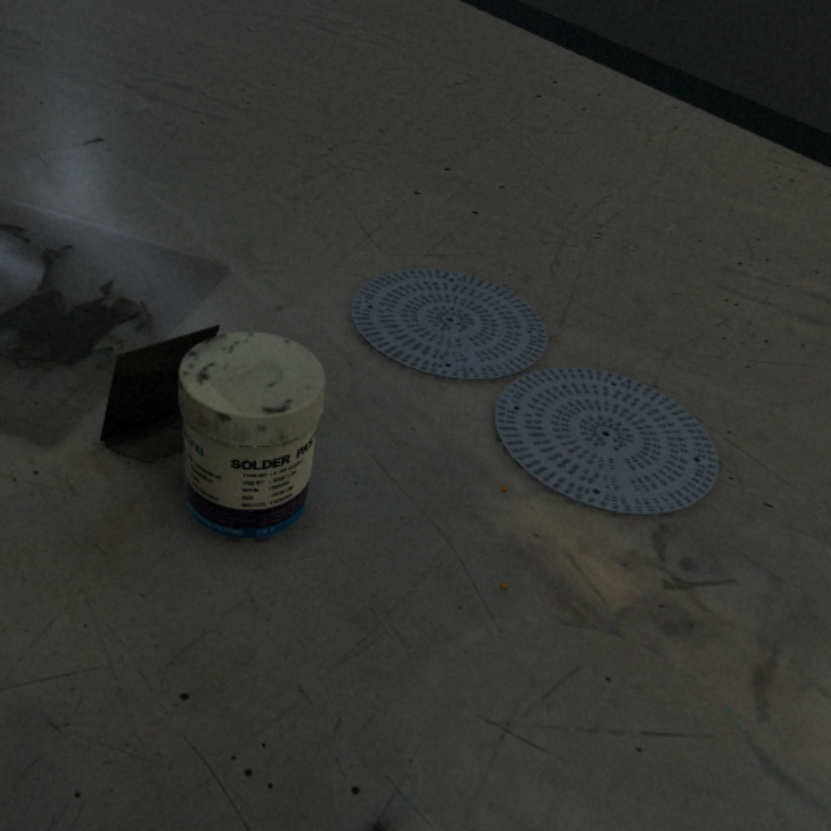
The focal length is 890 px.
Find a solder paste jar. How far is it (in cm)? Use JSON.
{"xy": [277, 392], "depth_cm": 37.1}
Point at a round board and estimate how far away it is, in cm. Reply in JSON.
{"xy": [540, 425], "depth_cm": 50.3}
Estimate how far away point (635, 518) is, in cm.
45.8
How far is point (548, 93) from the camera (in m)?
0.98
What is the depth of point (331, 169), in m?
0.74
